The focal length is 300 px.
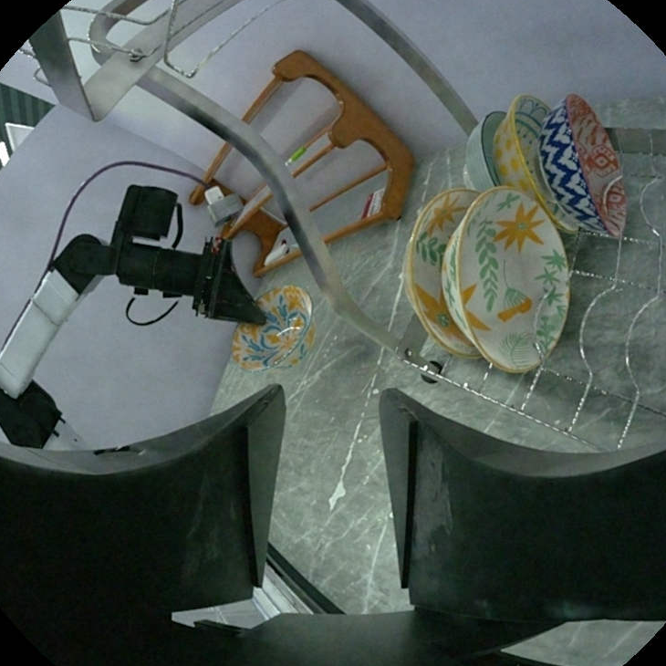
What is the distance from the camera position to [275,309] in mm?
397

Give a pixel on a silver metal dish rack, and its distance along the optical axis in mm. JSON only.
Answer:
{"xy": [160, 81], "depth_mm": 108}

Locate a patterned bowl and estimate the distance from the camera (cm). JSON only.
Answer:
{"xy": [577, 135], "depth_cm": 15.9}

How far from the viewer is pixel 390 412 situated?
0.091 metres

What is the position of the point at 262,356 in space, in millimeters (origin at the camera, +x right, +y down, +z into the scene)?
(-93, 30, 382)

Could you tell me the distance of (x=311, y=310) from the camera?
329mm

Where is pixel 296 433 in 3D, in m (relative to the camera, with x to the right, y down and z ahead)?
(-0.054, 0.146, 0.414)

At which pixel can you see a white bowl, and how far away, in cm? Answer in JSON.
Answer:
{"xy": [492, 301], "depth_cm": 20.6}

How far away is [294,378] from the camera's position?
48.0 cm

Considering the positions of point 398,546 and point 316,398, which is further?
point 316,398

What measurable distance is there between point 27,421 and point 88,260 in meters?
0.227

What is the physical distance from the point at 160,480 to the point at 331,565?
1.096 ft

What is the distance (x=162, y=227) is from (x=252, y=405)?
0.331 m

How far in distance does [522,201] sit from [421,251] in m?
0.087

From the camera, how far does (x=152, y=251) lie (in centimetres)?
30.8

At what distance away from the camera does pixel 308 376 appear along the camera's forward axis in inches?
17.80

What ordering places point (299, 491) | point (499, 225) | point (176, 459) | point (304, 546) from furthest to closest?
point (299, 491), point (304, 546), point (499, 225), point (176, 459)

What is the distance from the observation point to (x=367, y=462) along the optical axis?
303mm

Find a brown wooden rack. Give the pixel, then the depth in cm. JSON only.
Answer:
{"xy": [351, 128], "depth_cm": 38.9}

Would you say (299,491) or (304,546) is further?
(299,491)

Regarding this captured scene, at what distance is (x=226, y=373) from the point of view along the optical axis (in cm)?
72.1
